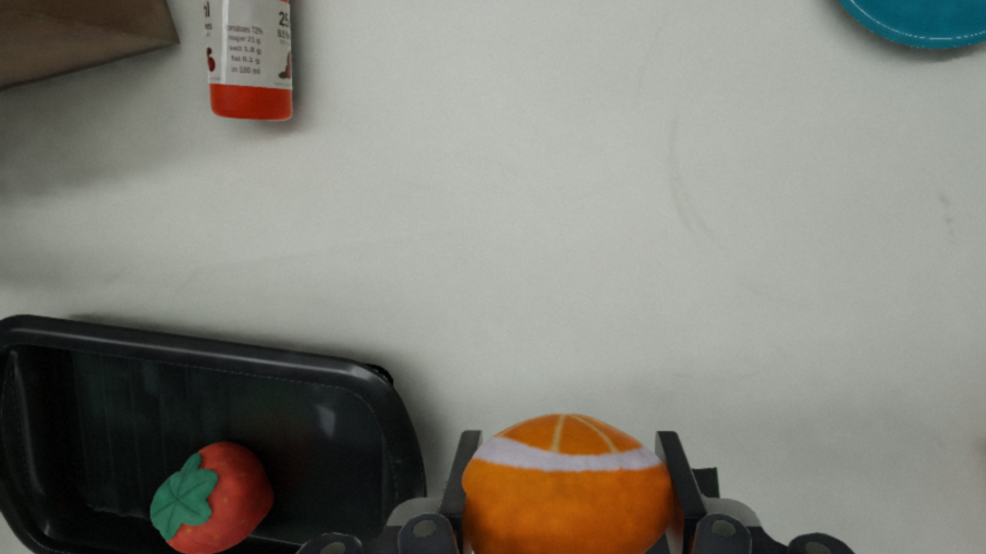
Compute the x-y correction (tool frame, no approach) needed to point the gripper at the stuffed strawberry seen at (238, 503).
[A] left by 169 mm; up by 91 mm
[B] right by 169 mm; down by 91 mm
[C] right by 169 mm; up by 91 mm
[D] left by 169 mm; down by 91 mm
[D]
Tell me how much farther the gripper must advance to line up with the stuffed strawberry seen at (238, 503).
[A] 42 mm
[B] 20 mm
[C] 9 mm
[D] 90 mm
[D]
